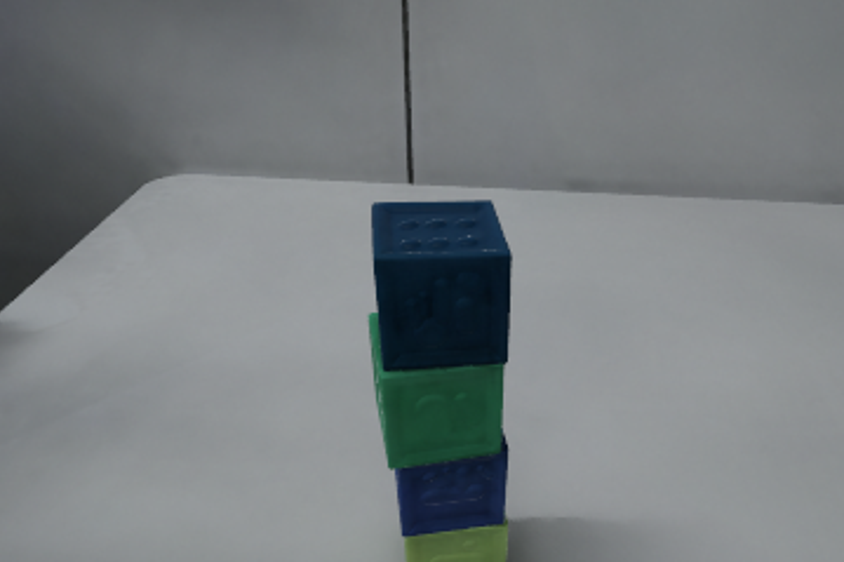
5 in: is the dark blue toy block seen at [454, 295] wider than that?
nope
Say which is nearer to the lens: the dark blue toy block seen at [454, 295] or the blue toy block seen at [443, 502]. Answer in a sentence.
It's the dark blue toy block.
